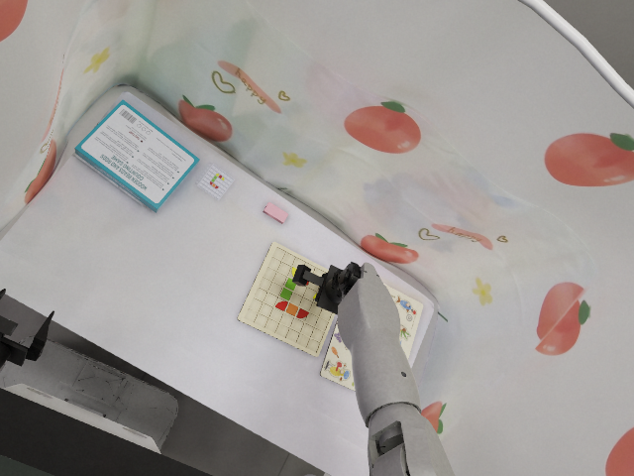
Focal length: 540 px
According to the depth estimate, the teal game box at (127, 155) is 1.2 metres from the camera.
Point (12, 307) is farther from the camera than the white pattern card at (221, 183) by 0.4 metres.
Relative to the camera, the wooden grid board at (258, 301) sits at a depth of 1.3 metres.
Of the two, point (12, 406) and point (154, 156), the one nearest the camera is point (12, 406).
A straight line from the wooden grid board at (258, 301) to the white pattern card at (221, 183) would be 0.3 metres long.
